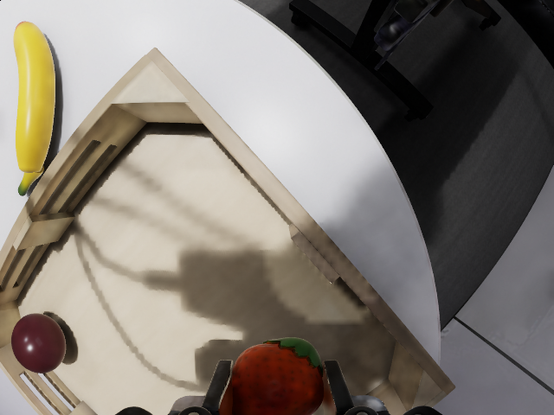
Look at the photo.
Prompt: In this photo, does the yellow banana @ (34, 135) lie less than 0.078m from the point the shot was taken from?
Response: No.

Prompt: Which is closer to the camera if you compare point (549, 230) and the plum @ (35, 329)?
Response: The plum @ (35, 329).

Prompt: For the log: distance between the plum @ (35, 329) and the yellow banana @ (34, 135)?
Response: 0.152m.

Prompt: Given point (481, 147) and point (149, 101), return the one farther from the camera.
Response: Point (481, 147).

Prompt: What's the as-the-crow-flies distance from point (35, 71) to point (149, 101)?
Response: 0.141m.

Prompt: Point (549, 230) and point (481, 147): distance?
Response: 0.431m.

Prompt: Could you figure out which of point (515, 51) and point (35, 71) is farther away?
Response: Point (515, 51).

